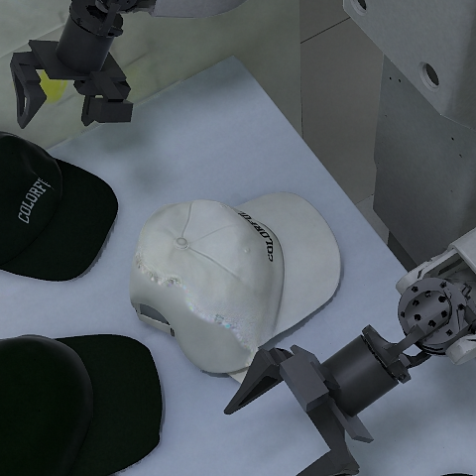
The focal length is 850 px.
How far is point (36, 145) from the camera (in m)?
1.179
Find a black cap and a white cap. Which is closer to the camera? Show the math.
Black cap: at (50, 208), depth ≈ 114.3 cm
White cap: at (207, 289), depth ≈ 91.8 cm
Comparison: 91.8 < 114.3
Closer: white cap
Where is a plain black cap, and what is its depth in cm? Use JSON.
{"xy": [53, 397], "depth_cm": 93.1}
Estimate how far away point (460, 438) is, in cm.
94.8
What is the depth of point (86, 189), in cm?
117.1
